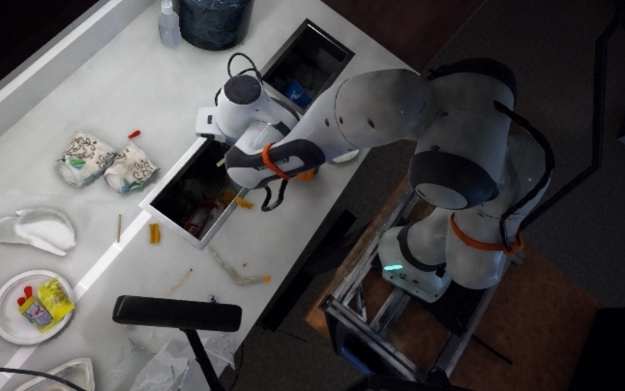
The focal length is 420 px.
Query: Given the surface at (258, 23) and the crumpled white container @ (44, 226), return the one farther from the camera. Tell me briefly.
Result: My answer is the surface at (258, 23).
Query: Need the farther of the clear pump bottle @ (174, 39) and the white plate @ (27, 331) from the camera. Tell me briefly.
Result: The clear pump bottle, it's more distant.
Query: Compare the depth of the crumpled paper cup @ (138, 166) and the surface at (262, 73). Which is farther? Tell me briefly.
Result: The surface at (262, 73) is deeper.
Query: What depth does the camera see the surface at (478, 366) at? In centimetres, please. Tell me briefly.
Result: It's about 116.7 cm away.
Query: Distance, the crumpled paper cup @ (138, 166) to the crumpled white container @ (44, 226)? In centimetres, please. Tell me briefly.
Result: My estimate is 24.2 cm.
